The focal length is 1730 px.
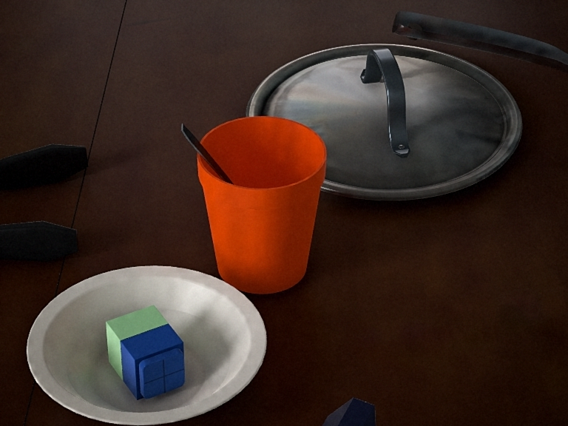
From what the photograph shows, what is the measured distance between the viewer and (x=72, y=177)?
3.876ft

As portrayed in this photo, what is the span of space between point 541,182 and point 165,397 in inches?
12.91

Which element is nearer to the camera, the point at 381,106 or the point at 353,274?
the point at 353,274

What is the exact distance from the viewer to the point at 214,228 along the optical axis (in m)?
1.065

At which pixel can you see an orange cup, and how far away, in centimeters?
(273, 179), 110.2 centimeters

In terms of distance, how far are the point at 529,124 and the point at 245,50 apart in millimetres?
229

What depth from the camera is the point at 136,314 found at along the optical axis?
1.011m

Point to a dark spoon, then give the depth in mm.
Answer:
[205,155], 1046 mm

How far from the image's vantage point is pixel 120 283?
104.6cm

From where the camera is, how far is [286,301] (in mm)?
1076

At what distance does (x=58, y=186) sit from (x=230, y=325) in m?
0.209

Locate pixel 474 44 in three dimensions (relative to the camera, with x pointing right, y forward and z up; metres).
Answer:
(0.123, 1.118, 0.109)

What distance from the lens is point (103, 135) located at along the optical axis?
4.011ft

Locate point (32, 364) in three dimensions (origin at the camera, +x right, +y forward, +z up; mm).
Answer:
(-143, 984, -86)

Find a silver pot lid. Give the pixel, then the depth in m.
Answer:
(397, 101), 1.181 m

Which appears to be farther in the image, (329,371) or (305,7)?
(305,7)

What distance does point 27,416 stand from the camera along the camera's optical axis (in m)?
0.994

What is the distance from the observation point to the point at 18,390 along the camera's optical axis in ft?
3.318

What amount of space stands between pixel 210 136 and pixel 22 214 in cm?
15.9

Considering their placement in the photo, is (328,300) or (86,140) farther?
(86,140)
